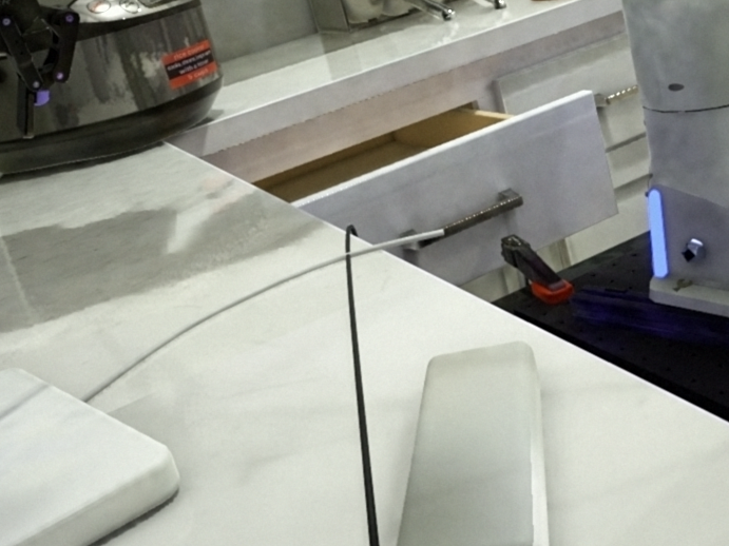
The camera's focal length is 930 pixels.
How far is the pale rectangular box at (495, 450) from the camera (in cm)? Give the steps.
Real size: about 4.0 cm
Edge pixels: (412, 450), (543, 450)
Size in the image = 543 - 412 = 131 px
Distance from the camera = focal length * real size / size in the image = 930 * 4.0 / 131 = 28.4 cm
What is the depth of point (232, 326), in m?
0.48
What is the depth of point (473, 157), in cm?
104.8
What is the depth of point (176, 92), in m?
1.06
